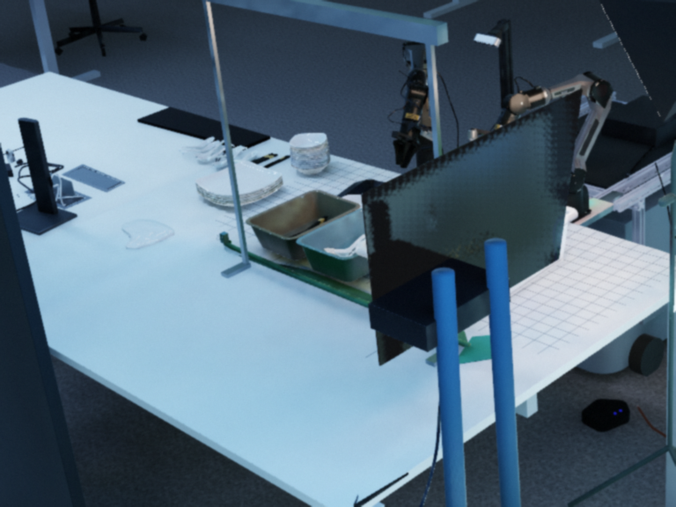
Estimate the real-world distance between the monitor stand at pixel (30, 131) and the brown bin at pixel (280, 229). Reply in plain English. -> 91cm
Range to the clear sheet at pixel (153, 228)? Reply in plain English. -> 406cm.
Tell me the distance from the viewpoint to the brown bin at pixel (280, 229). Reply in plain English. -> The depth is 391cm.
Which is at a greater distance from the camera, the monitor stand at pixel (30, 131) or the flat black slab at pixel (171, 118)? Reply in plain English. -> The flat black slab, it's more distant.
